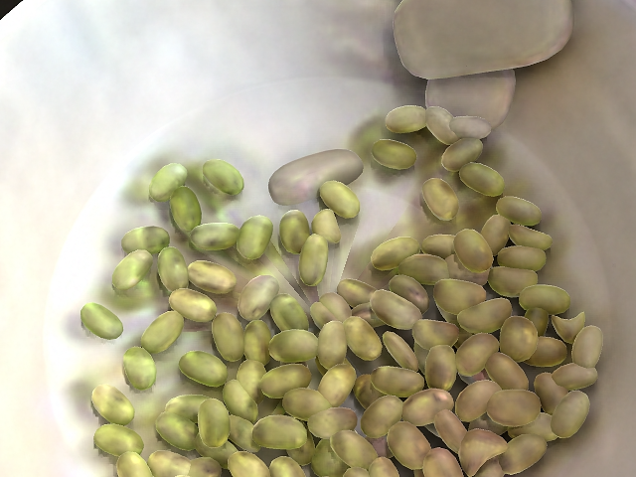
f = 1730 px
Checking: how far is the shelled bean at 254,247 from my camera right now (cm)? Just the number.
41.8
Estimate how far from the lens the shelled beans at 500,379 is. Report lengths in cm. Just the number.
39.3
the depth at the spot at 291,443 (cm)? Just the number.
38.9
From this vantage point, how far off is the spot at 401,233 (cm)? Just the number.
42.2
How far back from the lens is the spot at 307,21 (cm)? Just the number.
44.0
how far away is the spot at 479,436 from the camera in this shot
Report lengths in cm. Just the number.
38.5
